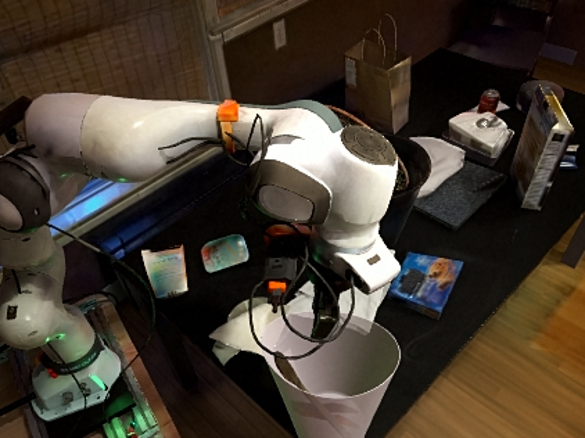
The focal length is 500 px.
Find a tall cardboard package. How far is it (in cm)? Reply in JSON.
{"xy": [541, 171], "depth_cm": 144.6}
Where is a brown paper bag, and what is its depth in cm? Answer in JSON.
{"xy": [366, 67], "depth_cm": 169.2}
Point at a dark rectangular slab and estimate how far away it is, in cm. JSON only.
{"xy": [441, 208], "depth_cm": 155.4}
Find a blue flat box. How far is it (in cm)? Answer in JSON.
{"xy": [424, 275], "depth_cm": 137.4}
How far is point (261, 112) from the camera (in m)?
0.678
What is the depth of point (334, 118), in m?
0.661
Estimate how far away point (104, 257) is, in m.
2.235
